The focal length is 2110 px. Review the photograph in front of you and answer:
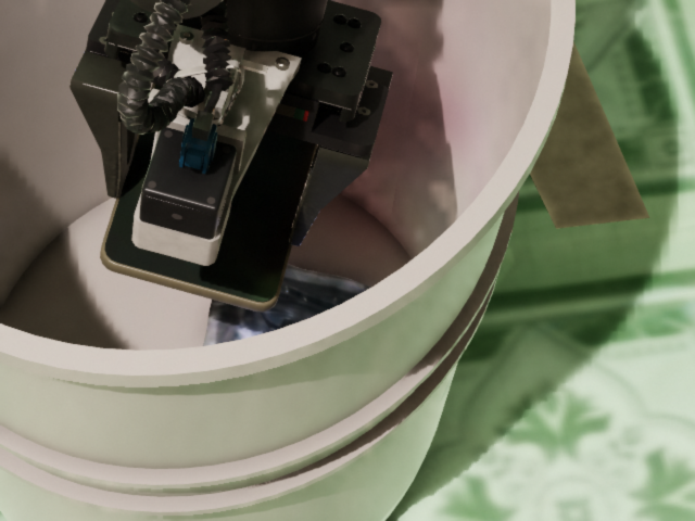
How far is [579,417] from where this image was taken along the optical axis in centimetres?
107.0

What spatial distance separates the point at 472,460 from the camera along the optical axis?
3.465 ft

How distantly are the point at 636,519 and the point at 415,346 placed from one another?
264mm

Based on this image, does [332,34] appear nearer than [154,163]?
No

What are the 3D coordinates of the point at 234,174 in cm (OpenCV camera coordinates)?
(-4.3, -3.2, 79.3)

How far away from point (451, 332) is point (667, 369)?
0.859 feet

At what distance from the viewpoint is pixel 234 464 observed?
2.718ft

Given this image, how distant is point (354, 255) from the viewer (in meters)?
1.103

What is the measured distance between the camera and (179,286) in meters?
0.890

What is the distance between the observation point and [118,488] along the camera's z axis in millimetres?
854

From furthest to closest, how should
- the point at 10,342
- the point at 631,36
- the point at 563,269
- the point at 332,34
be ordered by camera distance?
the point at 631,36 > the point at 563,269 > the point at 332,34 > the point at 10,342

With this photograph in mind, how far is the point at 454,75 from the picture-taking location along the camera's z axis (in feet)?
3.170

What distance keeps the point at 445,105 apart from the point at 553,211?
164 millimetres

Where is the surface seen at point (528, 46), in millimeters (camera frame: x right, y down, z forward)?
(73, -87, 852)

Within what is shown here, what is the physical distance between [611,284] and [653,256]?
1.15 inches

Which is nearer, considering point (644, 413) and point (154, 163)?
point (154, 163)

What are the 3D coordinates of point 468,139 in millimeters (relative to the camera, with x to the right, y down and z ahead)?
(56, -56, 971)

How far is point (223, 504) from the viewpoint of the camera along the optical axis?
33.71 inches

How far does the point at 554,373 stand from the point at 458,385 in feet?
0.164

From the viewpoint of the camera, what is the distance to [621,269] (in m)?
1.116

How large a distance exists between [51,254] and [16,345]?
1.234 feet

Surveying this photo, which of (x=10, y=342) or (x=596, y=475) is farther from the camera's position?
(x=596, y=475)

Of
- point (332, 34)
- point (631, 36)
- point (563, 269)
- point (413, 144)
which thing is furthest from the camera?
point (631, 36)
